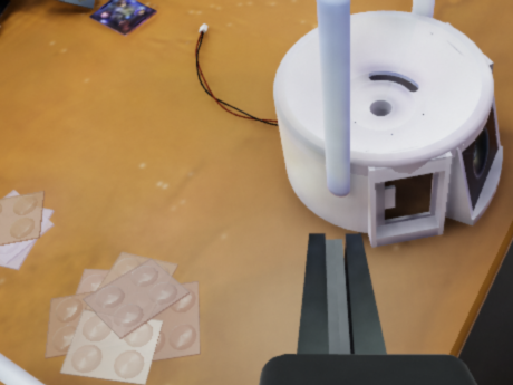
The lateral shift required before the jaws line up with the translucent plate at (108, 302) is 92 millimeters left.
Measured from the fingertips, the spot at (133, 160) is 195 millimeters away.
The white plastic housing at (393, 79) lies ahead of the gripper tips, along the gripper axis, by 185 millimeters.
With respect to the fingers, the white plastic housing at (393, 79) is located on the right.
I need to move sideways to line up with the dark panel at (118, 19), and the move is 130 millimeters left.
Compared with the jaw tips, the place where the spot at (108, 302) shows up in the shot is lower.
